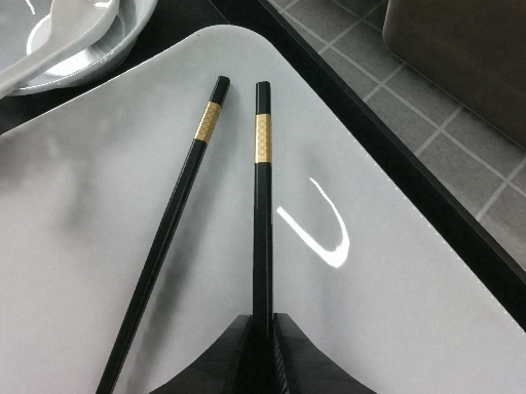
the white spoon at (87, 28) depth estimate: 151 mm
the white spoon at (87, 28) up/down offset (gripper frame): up: 167 mm
the white spoon at (87, 28) left-right offset from the jaws: left: 117 mm
